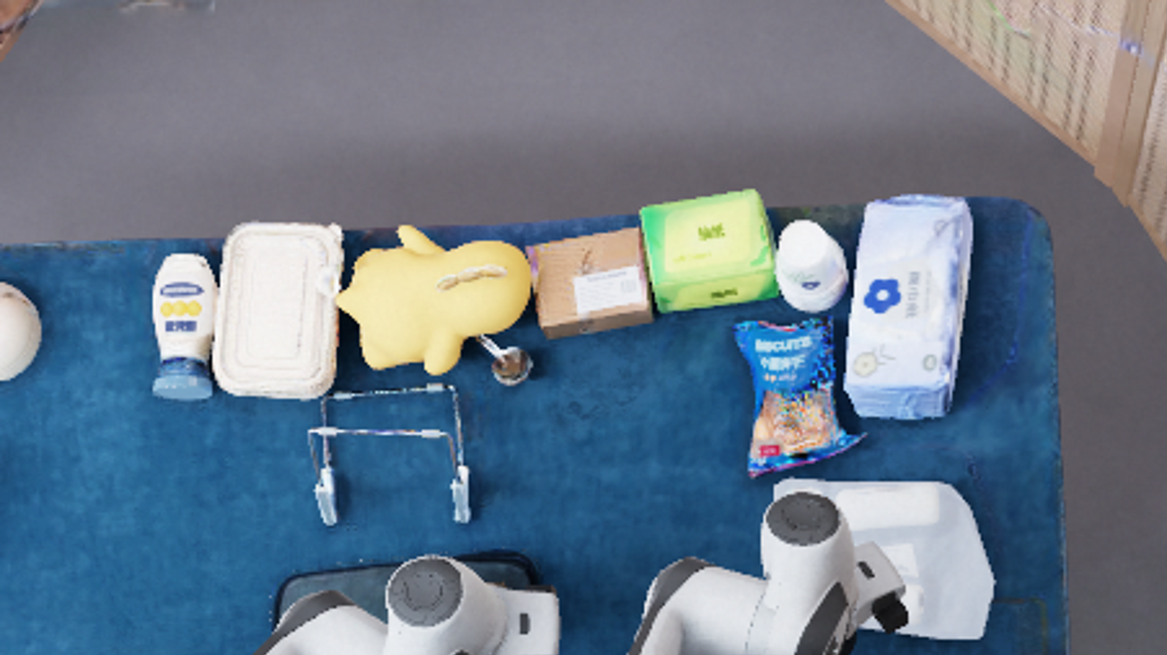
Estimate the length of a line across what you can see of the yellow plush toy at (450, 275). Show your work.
Real span ~ 18.1 cm
Edge pixels: (362, 336), (501, 241)
Span in the image = sqrt((501 - 362)**2 + (336 - 241)**2) = 168 px
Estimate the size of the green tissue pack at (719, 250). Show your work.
Real span ~ 13.5 cm
Edge pixels: (649, 262), (773, 241)
Span in the image = sqrt((773 - 649)**2 + (262 - 241)**2) = 126 px
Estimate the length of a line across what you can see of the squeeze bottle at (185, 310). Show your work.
Real span ~ 11.4 cm
Edge pixels: (185, 253), (185, 356)
Span in the image = 356 - 253 = 103 px
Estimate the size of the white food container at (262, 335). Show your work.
Real span ~ 18.7 cm
Edge pixels: (271, 393), (282, 222)
Span in the image = sqrt((282 - 271)**2 + (393 - 222)**2) = 171 px
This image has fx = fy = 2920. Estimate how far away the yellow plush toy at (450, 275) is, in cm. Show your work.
Depth = focal length * real span / span in the image = 2920 * 18.1 / 168 = 314.6 cm
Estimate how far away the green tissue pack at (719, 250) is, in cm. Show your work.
Depth = focal length * real span / span in the image = 2920 * 13.5 / 126 = 312.9 cm
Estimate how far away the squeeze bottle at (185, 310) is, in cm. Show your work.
Depth = focal length * real span / span in the image = 2920 * 11.4 / 103 = 323.2 cm
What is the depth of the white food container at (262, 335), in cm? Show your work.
Depth = focal length * real span / span in the image = 2920 * 18.7 / 171 = 319.3 cm
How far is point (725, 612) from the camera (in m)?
2.692
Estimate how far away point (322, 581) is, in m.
3.164
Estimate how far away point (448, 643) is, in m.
2.684
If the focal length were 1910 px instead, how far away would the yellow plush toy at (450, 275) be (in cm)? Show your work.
Depth = focal length * real span / span in the image = 1910 * 18.1 / 168 = 205.8 cm
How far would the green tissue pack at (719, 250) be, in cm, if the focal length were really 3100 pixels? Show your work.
Depth = focal length * real span / span in the image = 3100 * 13.5 / 126 = 332.1 cm
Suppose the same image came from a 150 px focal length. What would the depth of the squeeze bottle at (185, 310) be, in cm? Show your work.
Depth = focal length * real span / span in the image = 150 * 11.4 / 103 = 16.6 cm
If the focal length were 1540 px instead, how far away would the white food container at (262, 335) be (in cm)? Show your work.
Depth = focal length * real span / span in the image = 1540 * 18.7 / 171 = 168.4 cm
